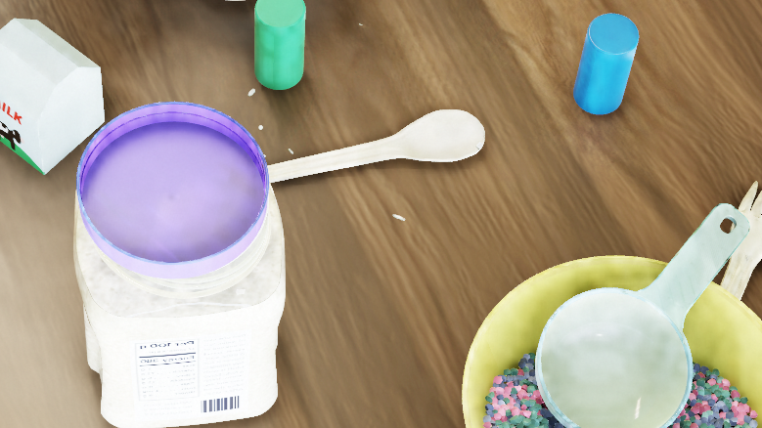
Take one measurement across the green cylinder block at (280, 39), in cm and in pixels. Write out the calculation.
Real size ~ 2.8 cm
Edge pixels: (254, 39), (303, 39)
Apparent size = 303 - 254 = 49 px
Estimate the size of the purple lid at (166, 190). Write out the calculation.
Real size ~ 9.3 cm
Edge pixels: (76, 190), (268, 190)
Apparent size = 268 - 76 = 192 px
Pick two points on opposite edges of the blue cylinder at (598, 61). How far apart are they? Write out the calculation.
Real size ~ 2.8 cm
Edge pixels: (581, 57), (629, 69)
Apparent size = sqrt((629 - 581)**2 + (69 - 57)**2) = 49 px
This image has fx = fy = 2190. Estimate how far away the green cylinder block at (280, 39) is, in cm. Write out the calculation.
Depth = focal length * real size / apparent size = 2190 * 2.8 / 49 = 125.1 cm
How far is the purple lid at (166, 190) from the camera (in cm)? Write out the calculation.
Depth = focal length * real size / apparent size = 2190 * 9.3 / 192 = 106.1 cm
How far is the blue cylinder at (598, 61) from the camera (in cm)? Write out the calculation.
Depth = focal length * real size / apparent size = 2190 * 2.8 / 49 = 125.1 cm
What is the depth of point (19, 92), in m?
1.207
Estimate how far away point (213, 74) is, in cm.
128.9
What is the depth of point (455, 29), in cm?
131.0
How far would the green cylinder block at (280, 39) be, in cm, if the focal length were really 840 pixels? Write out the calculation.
Depth = focal length * real size / apparent size = 840 * 2.8 / 49 = 48.0 cm
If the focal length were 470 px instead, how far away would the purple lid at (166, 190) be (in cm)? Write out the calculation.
Depth = focal length * real size / apparent size = 470 * 9.3 / 192 = 22.8 cm
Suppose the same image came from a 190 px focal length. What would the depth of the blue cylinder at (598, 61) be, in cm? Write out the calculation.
Depth = focal length * real size / apparent size = 190 * 2.8 / 49 = 10.9 cm
